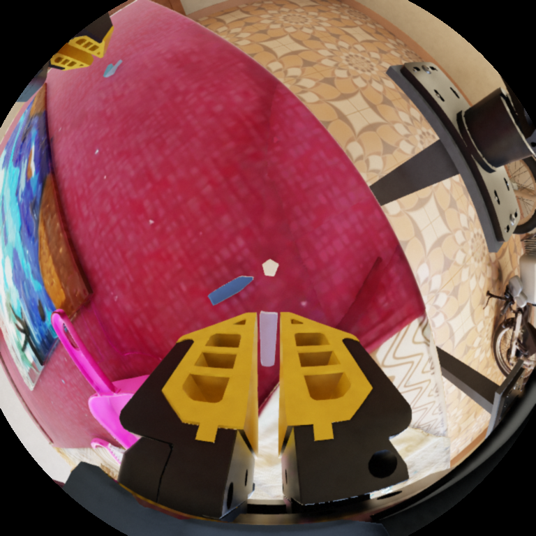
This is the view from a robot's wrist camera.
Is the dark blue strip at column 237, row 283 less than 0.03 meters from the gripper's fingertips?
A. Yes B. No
B
